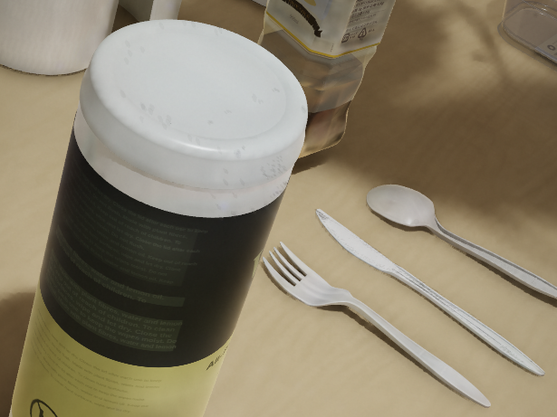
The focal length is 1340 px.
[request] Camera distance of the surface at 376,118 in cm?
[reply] 89.3 cm
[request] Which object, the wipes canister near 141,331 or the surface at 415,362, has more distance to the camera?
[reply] The surface at 415,362
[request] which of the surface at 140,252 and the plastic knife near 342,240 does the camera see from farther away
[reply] The plastic knife near 342,240
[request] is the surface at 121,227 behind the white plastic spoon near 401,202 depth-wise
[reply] No
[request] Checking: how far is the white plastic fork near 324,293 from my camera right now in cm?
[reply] 74.4 cm
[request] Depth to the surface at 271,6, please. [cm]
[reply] 76.3 cm
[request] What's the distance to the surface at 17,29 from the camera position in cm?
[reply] 80.6 cm
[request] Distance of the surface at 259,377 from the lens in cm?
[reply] 68.7 cm
